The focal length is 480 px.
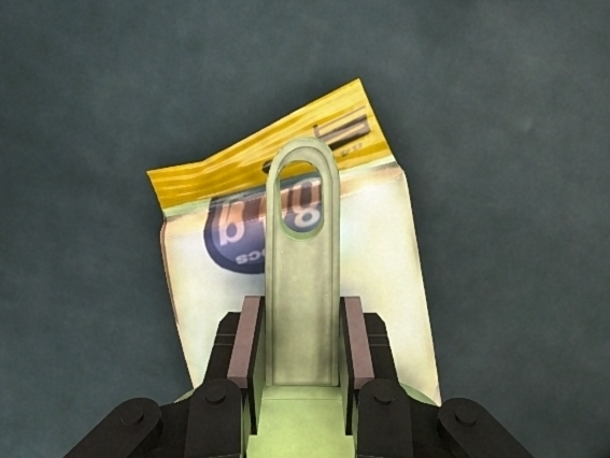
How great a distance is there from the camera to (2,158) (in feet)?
0.664

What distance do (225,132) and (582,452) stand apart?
0.221 meters

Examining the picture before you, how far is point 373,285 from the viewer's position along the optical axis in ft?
0.576

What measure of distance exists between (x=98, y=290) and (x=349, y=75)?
143 mm

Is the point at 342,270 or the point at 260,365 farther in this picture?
the point at 342,270

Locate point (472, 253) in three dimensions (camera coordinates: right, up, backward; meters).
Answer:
(0.072, -0.010, -0.206)

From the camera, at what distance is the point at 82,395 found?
230mm

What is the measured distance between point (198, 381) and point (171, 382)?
0.041 meters

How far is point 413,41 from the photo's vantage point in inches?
7.29

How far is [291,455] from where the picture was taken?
0.529 feet

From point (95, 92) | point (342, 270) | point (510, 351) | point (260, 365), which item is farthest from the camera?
point (510, 351)

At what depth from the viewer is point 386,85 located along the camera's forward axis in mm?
190

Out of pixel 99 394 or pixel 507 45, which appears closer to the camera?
pixel 507 45

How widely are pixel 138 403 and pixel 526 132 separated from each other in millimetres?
170

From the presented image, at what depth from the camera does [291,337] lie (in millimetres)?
153

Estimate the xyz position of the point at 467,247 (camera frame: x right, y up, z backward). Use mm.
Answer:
(69, -8, -205)

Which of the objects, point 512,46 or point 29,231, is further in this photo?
point 29,231

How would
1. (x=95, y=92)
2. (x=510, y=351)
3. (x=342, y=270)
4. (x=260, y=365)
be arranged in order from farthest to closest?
(x=510, y=351) → (x=95, y=92) → (x=342, y=270) → (x=260, y=365)

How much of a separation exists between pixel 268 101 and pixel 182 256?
0.229 ft

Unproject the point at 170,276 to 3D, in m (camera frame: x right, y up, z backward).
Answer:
(-0.052, -0.018, -0.187)

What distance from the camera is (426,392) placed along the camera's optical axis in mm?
189

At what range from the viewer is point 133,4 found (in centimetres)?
18.5

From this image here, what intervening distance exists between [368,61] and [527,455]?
143 mm
